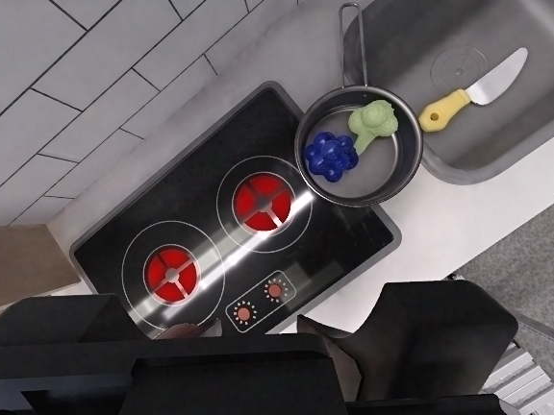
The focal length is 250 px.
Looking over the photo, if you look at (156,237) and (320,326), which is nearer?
(320,326)

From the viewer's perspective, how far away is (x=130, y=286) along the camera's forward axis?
24.9 centimetres

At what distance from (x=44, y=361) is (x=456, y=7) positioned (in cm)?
42.1

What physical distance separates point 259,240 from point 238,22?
0.188 metres

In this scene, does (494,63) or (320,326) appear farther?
(494,63)

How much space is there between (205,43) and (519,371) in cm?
37.5

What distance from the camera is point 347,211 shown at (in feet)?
0.750

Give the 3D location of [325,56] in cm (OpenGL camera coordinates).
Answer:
(4.4, 14.1, -23.8)

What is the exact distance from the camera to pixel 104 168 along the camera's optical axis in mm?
254

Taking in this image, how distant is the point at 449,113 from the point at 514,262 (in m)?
0.855

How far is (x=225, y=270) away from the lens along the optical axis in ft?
0.784

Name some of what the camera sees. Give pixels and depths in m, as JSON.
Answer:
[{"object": "blue toy grapes", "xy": [324, 148], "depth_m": 0.198}, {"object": "green toy vegetable", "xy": [365, 121], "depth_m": 0.203}, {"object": "toy knife", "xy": [487, 90], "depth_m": 0.279}]

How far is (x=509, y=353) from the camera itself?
0.225 m

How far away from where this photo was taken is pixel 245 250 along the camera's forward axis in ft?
0.779

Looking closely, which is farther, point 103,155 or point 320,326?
point 103,155

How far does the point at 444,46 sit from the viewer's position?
29.0 cm

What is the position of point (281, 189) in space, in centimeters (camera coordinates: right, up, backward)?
(0.3, 1.6, -23.5)

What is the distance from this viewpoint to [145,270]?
0.811ft
